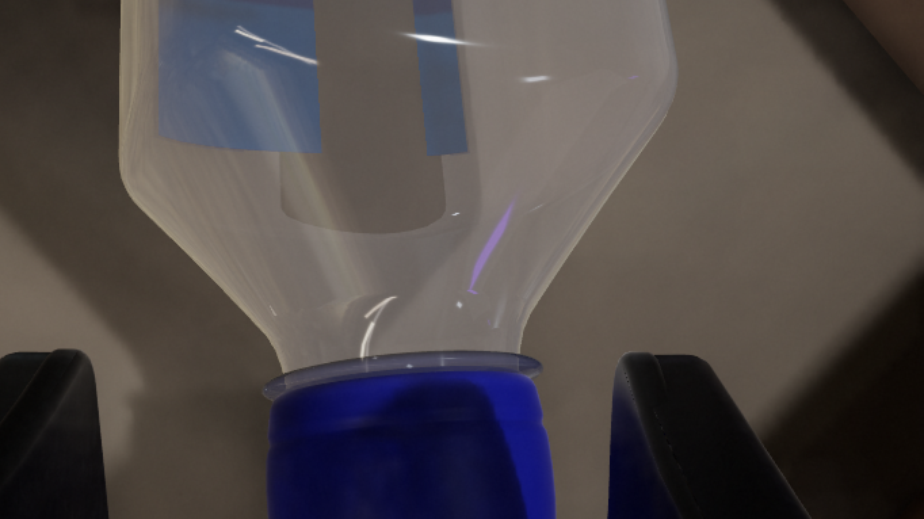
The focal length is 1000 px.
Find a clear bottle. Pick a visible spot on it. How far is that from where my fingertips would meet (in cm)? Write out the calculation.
Where the fingertips would meet: pixel (352, 458), depth: about 8.5 cm
Clear bottle: pixel (465, 58), depth: about 9.5 cm
Forward = object depth - fingertip depth = 9.5 - 8.5 = 1.0 cm
Right of the fingertips: about 1.0 cm
Down from the fingertips: about -3.5 cm
Total distance = sqrt(forward^2 + right^2 + down^2) = sqrt(1.0^2 + 1.0^2 + (-3.5)^2) = 3.8 cm
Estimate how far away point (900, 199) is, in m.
0.180
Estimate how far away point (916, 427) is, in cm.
16.5
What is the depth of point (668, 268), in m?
0.163
